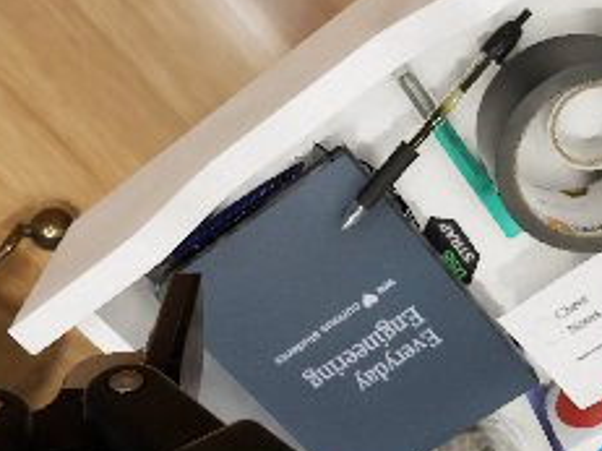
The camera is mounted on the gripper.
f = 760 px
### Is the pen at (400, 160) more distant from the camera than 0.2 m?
yes

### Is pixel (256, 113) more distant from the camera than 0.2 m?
yes

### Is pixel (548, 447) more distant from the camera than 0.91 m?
no

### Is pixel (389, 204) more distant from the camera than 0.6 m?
no

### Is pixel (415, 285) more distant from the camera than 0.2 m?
yes

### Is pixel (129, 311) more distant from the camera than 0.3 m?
yes

